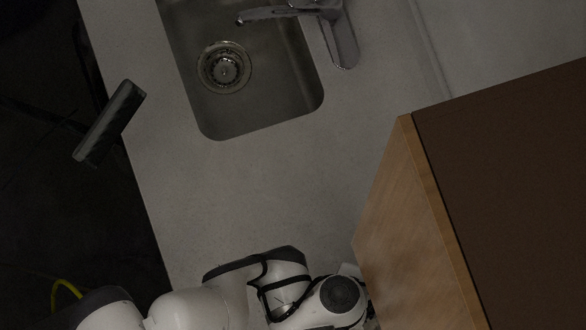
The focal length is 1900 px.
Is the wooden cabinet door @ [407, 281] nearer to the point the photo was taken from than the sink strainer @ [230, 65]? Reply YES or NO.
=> YES
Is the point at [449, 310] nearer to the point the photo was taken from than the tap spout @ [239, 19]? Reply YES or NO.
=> YES
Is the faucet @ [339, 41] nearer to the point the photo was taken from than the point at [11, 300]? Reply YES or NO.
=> YES
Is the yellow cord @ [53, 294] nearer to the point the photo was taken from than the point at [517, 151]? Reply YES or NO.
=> NO
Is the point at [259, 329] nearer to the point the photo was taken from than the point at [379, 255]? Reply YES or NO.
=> NO
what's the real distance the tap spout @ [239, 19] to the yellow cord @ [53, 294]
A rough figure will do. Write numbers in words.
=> two feet
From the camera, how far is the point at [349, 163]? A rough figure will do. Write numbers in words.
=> twelve feet
